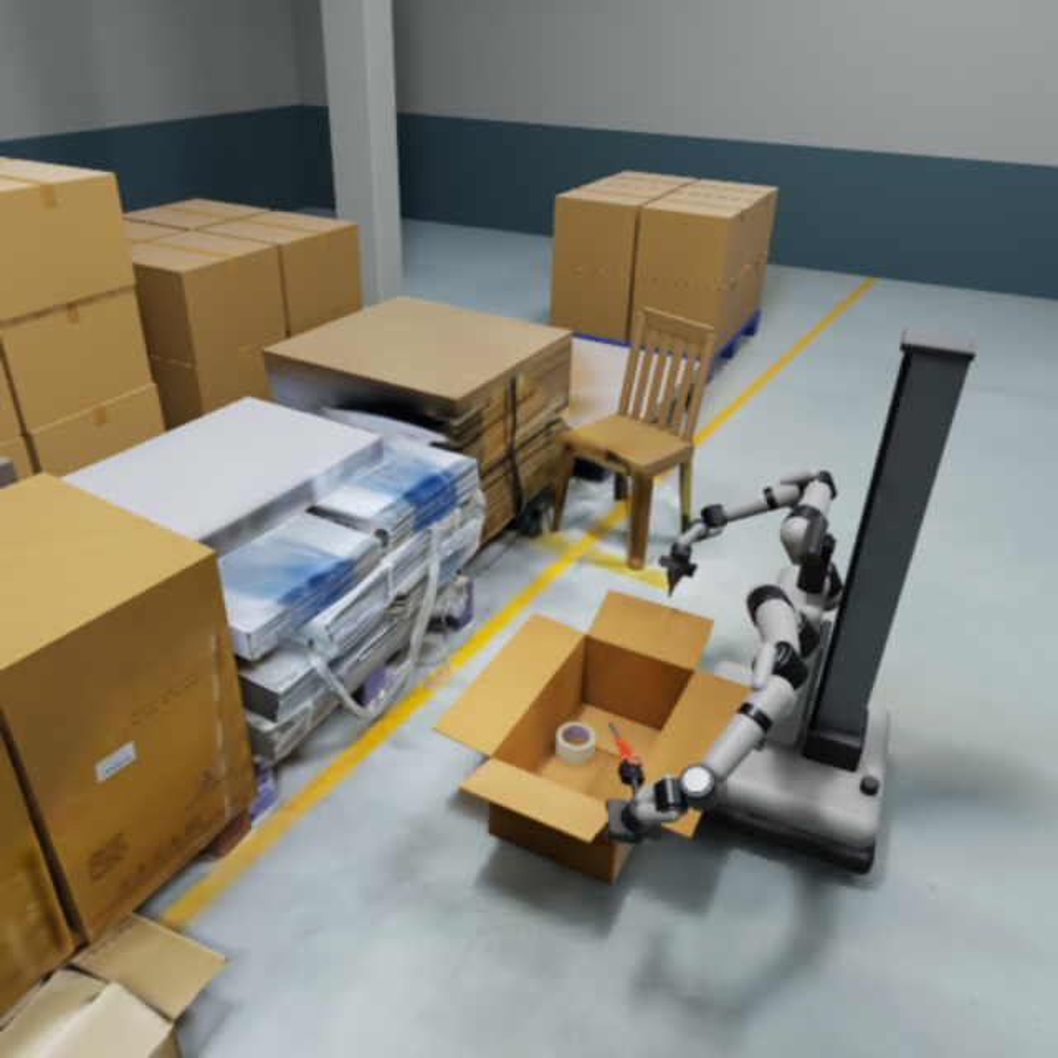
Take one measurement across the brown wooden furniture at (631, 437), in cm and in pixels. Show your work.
True size ≈ 44.0 cm
Opposite edges: (574, 429), (694, 447)
Size in the image = √((694 − 574)² + (447 − 429)²) = 121 px
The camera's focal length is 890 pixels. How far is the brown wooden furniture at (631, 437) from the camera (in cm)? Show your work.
Depth = focal length × true size ÷ size in the image = 890 × 44.0 ÷ 121 = 323.6 cm
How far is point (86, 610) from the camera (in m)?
1.48
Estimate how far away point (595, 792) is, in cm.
228.1
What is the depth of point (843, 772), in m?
2.11
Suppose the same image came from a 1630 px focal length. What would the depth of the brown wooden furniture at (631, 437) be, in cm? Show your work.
Depth = focal length × true size ÷ size in the image = 1630 × 44.0 ÷ 121 = 592.7 cm
